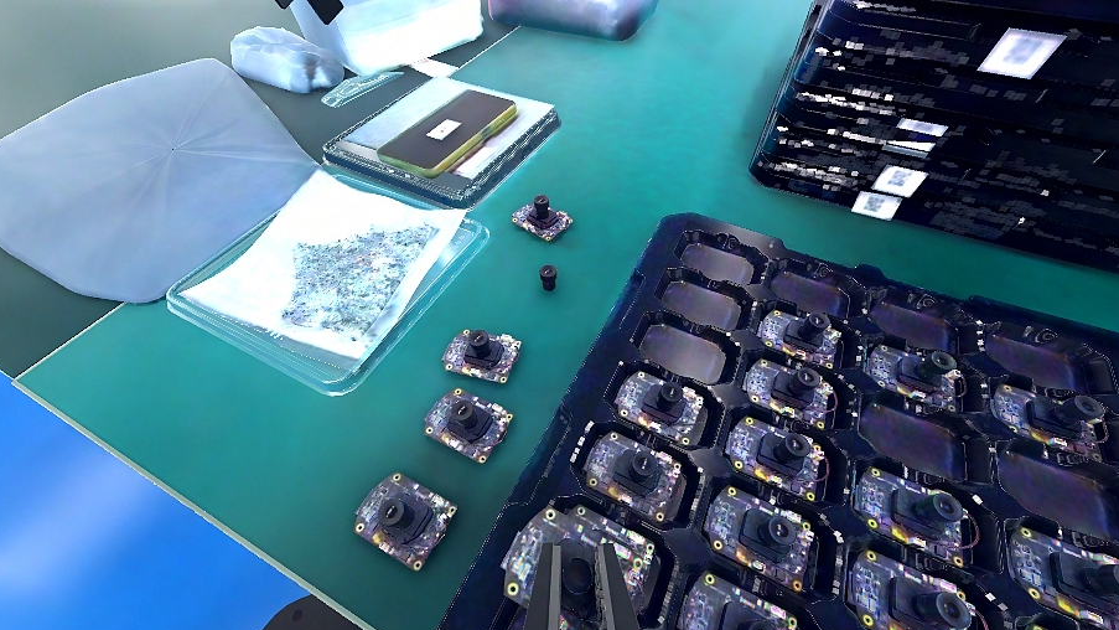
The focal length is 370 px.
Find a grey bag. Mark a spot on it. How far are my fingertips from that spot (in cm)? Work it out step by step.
Where the fingertips would meet: pixel (577, 572), depth ≈ 15.0 cm
Grey bag: pixel (114, 174), depth ≈ 40.9 cm
Ahead = object depth - fingertip depth = 40.9 - 15.0 = 25.9 cm
Right of the fingertips ≈ -50.1 cm
Down from the fingertips ≈ -28.7 cm
Distance = √(ahead² + right² + down²) = √(25.9² + (-50.1)² + (-28.7)²) = 63.3 cm
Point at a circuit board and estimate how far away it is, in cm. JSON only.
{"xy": [649, 470], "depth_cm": 20.9}
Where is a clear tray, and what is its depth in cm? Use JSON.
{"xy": [223, 284], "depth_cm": 31.5}
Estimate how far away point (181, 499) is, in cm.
23.6
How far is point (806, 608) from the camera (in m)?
0.190
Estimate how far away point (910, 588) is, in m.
0.195
